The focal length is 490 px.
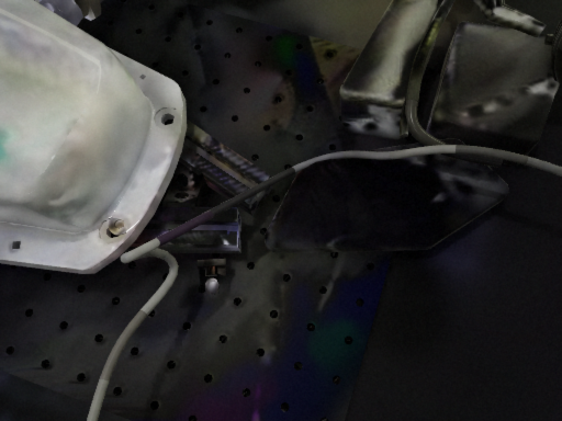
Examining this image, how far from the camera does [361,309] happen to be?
31.7 centimetres

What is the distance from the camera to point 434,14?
33.8 cm

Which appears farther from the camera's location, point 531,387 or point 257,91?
point 257,91

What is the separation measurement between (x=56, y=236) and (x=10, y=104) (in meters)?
0.086

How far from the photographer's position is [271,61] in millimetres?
381

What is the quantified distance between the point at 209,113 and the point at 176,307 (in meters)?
0.146

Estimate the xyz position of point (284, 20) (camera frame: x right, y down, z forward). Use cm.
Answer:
(0.3, -16.0, 40.9)

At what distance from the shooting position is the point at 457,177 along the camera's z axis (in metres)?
0.331

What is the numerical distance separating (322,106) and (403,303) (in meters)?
0.155

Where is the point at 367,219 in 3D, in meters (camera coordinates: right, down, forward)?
(0.057, 0.006, 0.323)

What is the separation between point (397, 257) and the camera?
1.111 ft

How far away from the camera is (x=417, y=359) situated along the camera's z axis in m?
0.316

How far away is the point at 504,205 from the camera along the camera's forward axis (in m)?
0.350

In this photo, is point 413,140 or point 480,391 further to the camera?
point 413,140

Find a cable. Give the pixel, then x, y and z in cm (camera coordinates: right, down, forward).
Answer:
[163,291], at (-6.6, 4.5, 27.1)

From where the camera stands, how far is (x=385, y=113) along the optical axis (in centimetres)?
32.8

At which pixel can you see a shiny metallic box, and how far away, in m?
(375, 88), 0.320 m

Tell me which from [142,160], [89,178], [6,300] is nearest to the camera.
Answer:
[89,178]

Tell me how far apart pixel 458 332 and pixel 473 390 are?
3.6 cm
